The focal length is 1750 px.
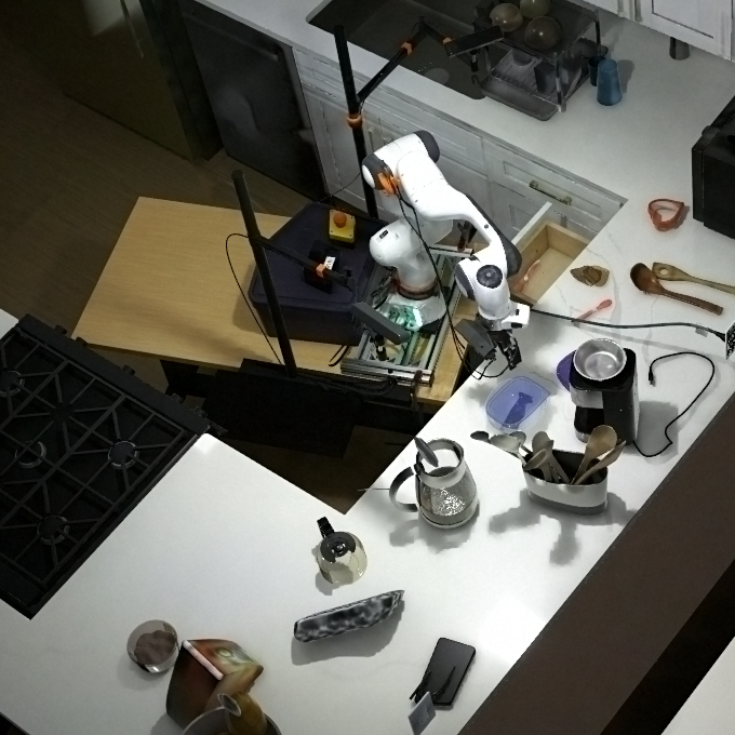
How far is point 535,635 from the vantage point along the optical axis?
4383 millimetres

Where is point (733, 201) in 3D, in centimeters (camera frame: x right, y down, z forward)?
(102.5, -46.5, 489.5)

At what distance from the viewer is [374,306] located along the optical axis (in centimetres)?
527.0

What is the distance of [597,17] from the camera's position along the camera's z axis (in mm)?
5334

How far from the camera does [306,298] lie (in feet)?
16.863

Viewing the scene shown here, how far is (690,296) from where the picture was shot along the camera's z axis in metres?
4.924

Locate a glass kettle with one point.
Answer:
(440, 503)

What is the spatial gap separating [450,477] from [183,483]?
81.6 cm

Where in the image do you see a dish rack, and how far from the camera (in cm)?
(497, 85), 554.0 cm

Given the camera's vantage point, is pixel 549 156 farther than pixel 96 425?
Yes

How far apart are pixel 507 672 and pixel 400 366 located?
1.141 metres

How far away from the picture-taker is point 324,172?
20.972 feet

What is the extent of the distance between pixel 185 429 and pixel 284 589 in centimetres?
62.3

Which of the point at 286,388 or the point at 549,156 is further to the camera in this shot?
the point at 286,388

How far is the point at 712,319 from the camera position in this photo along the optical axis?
488.1 centimetres

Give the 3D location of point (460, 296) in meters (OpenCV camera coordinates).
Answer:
(0.285, -0.216, 5.325)

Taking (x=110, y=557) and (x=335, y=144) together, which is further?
(x=335, y=144)

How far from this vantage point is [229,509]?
4754mm

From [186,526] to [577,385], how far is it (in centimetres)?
112.8
